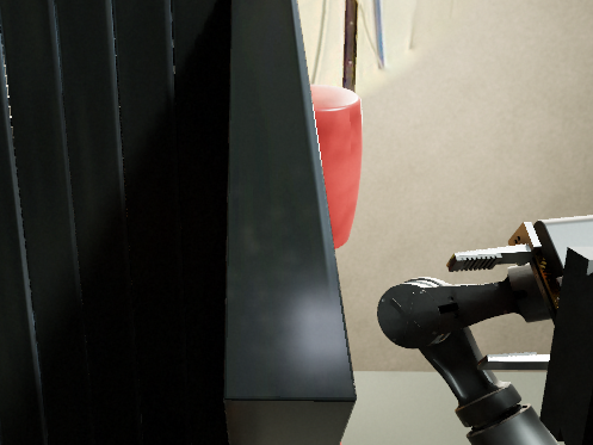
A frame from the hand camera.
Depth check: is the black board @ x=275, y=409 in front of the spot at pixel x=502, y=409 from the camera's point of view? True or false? True.
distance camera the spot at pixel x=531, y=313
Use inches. Maybe 23.0 in.
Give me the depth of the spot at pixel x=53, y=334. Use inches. Approximately 5.9 in.
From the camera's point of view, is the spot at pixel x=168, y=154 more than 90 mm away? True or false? True.
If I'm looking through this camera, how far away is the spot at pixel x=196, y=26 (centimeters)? 12.8 cm from the camera.
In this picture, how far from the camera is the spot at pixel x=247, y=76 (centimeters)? Its depth is about 9.8 cm.
